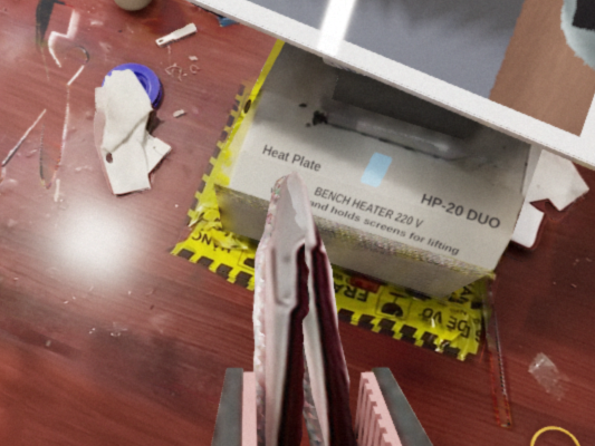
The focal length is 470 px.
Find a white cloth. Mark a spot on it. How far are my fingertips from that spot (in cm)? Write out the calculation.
Where the fingertips would meet: pixel (306, 405), depth ≈ 11.8 cm
White cloth: pixel (122, 113), depth ≈ 37.5 cm
Forward = object depth − fingertip depth = 37.5 − 11.8 = 25.7 cm
Right of the fingertips ≈ -11.7 cm
Down from the fingertips ≈ -15.6 cm
Total distance = √(forward² + right² + down²) = √(25.7² + (-11.7)² + (-15.6)²) = 32.3 cm
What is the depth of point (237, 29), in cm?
43.3
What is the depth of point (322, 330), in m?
0.13
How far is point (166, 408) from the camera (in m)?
0.34
